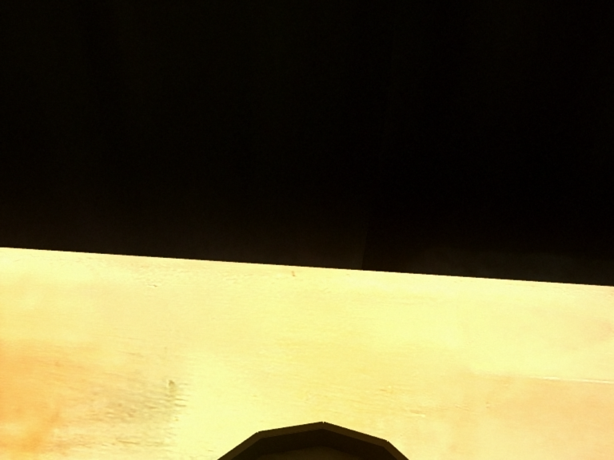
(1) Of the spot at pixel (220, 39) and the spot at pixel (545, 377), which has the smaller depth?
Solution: The spot at pixel (545, 377).
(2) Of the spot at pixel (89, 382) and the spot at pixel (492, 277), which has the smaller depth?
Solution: The spot at pixel (89, 382).
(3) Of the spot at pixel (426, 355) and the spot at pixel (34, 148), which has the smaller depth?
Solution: The spot at pixel (426, 355).
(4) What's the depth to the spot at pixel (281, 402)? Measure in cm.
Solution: 33.2 centimeters.
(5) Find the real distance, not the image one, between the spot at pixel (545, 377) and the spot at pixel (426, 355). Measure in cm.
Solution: 6.0 centimeters.
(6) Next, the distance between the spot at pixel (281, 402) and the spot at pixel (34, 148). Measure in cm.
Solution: 47.8 centimeters.
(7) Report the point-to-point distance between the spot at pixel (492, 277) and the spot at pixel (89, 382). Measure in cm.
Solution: 52.2 centimeters.
